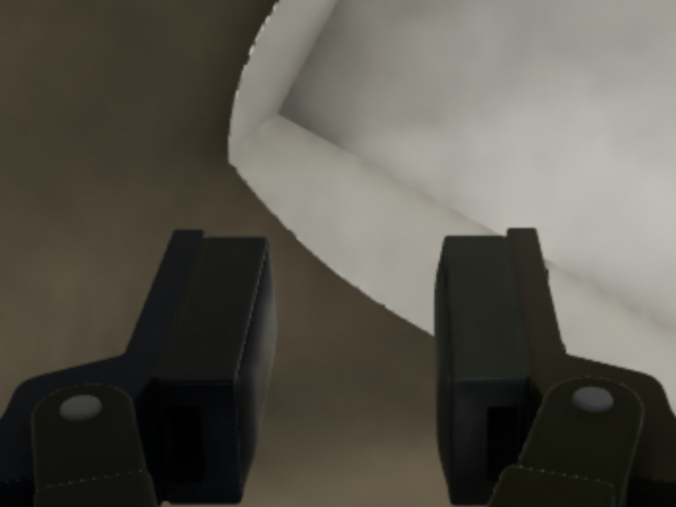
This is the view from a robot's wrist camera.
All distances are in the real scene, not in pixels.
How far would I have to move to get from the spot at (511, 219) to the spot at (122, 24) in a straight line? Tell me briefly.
Straight line: 3.8in.
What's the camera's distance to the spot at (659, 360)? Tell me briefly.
It's about 11.2in away.
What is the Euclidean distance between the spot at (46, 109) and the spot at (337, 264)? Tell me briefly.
~2.9in
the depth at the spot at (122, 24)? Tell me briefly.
Estimated at 10.7in.
